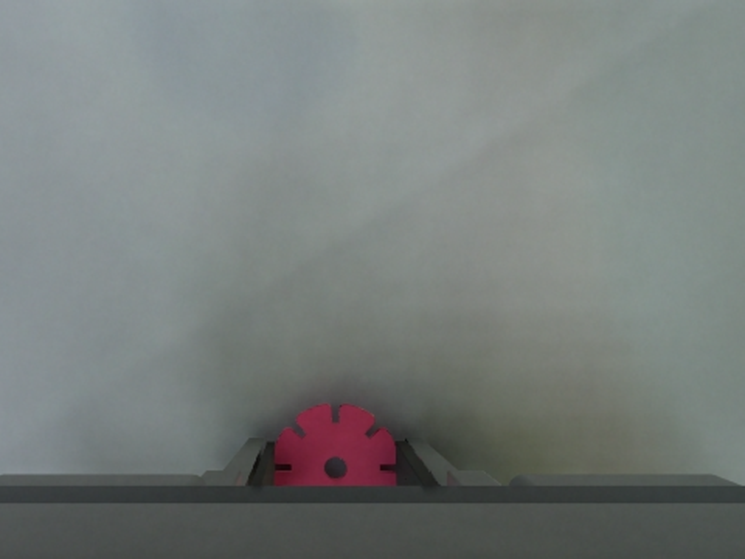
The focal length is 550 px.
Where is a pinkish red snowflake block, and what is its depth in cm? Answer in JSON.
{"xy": [374, 451], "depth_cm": 14.0}
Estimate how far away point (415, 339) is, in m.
0.147
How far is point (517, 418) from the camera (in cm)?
14.6
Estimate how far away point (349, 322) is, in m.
0.147
